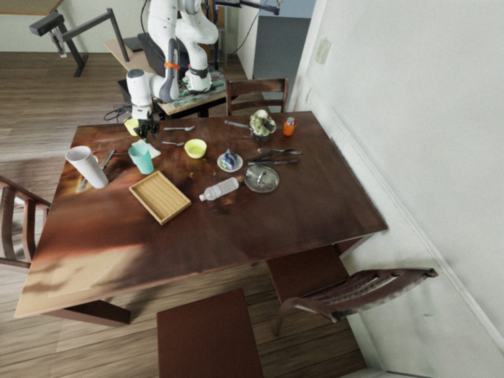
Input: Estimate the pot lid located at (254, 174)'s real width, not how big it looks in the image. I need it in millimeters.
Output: approx. 192 mm
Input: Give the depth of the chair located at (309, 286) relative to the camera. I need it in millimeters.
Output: approx. 1126 mm
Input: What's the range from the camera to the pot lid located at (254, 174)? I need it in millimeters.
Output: approx. 1149 mm
